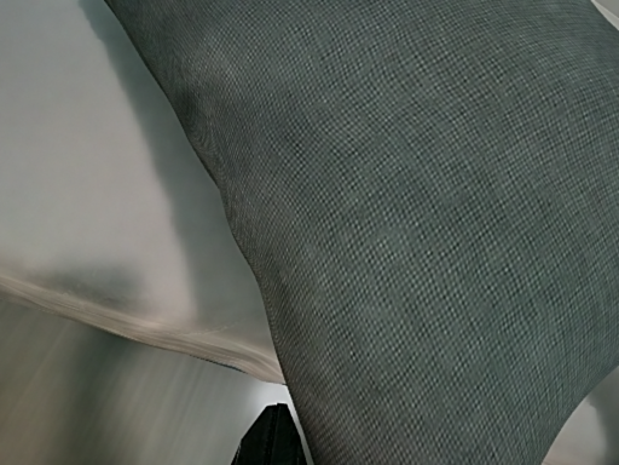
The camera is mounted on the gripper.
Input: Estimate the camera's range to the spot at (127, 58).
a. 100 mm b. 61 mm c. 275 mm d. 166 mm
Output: c
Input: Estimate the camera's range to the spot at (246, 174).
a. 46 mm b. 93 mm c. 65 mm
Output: b
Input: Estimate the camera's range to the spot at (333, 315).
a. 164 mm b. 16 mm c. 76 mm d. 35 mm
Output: c
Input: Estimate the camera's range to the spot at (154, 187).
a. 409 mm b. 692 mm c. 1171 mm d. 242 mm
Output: d
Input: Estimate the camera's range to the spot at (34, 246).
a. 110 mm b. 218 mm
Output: b
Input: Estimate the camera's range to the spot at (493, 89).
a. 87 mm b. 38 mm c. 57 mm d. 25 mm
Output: a
